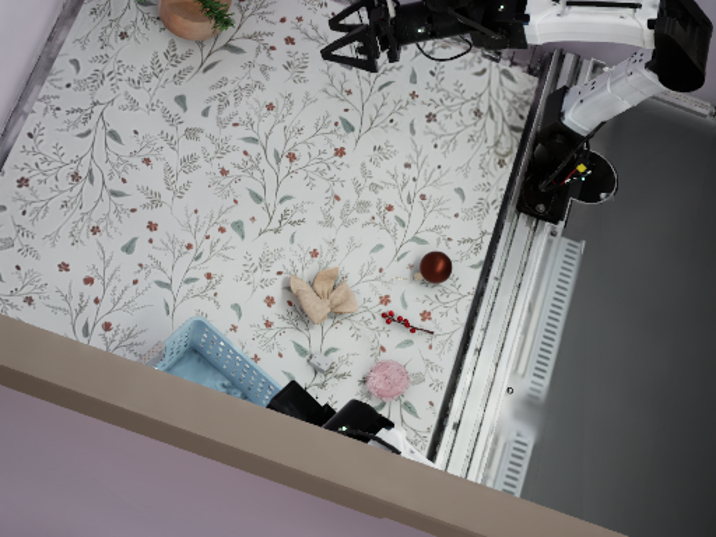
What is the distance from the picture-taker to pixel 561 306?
8.070 ft

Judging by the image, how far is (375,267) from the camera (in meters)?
2.433

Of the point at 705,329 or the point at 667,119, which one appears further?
the point at 667,119

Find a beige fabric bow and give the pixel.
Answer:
(333,299)

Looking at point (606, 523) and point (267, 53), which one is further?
point (267, 53)

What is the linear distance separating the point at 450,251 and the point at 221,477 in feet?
4.038

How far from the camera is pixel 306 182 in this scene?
97.51 inches

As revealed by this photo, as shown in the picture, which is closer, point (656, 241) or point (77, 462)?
point (77, 462)

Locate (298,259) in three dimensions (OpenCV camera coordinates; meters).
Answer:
(-0.086, -0.013, 2.415)

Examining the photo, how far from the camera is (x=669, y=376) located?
96.14 inches

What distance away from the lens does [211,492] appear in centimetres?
131.5

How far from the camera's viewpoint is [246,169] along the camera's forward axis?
8.092 feet

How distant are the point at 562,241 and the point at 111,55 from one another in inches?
29.01

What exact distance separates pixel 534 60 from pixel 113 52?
2.206 ft

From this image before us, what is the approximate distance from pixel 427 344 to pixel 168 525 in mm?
1020

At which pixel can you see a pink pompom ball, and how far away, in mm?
(389, 378), 2309 mm

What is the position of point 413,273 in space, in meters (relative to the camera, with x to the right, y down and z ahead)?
(0.081, 0.007, 2.442)

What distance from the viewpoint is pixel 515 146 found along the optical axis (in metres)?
2.580

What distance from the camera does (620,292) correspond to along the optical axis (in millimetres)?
2492
